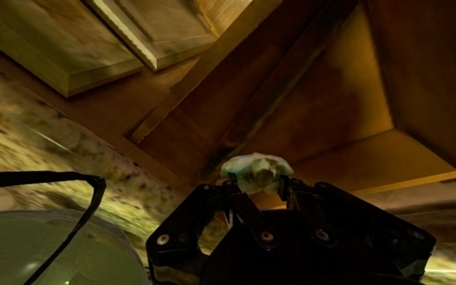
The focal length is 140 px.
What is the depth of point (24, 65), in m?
0.143
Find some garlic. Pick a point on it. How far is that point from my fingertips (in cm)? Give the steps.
Where the fingertips would meet: pixel (252, 173), depth: about 16.7 cm
Garlic: pixel (250, 169), depth: about 13.6 cm
Forward = object depth - fingertip depth = 13.6 - 16.7 = -3.1 cm
Right of the fingertips: about -0.6 cm
Down from the fingertips: about -1.0 cm
Distance = sqrt(forward^2 + right^2 + down^2) = sqrt((-3.1)^2 + (-0.6)^2 + (-1.0)^2) = 3.3 cm
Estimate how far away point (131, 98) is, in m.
0.233
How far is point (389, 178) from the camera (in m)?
0.180
